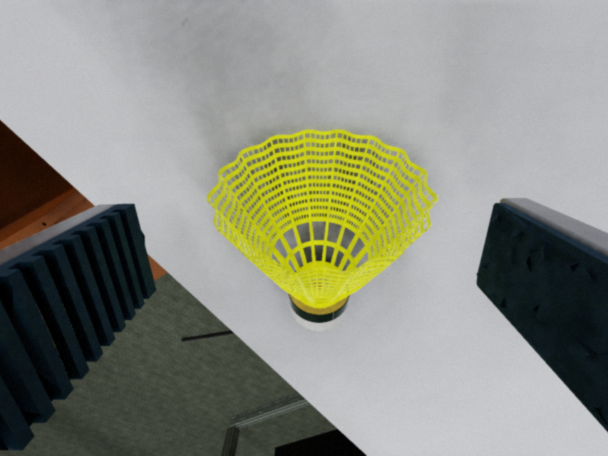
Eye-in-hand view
1. Determine the additional camera distance of the surface at [383, 392] over the yellow shuttlecock @ [318, 312].
(A) 4.1 in
(B) 1.3 in
(C) 2.8 in
(D) 1.9 in
C
2. Determine the additional camera distance of the surface at [380, 410] over the surface at [601, 204].
(A) 3.0 in
(B) 1.5 in
(C) 0.8 in
A
3. Determine the additional camera distance of the surface at [291, 387] over the surface at [539, 200].
(A) 42.7 in
(B) 20.3 in
(C) 9.7 in
(D) 4.6 in
A
4. Which is the more faraway one, the surface at [285, 274] or the surface at [415, 113]?
(A) the surface at [285, 274]
(B) the surface at [415, 113]
B
5. I want to know how far the yellow shuttlecock @ [318, 312] is from the surface at [383, 392].
(A) 4.3 in
(B) 6.4 in
A
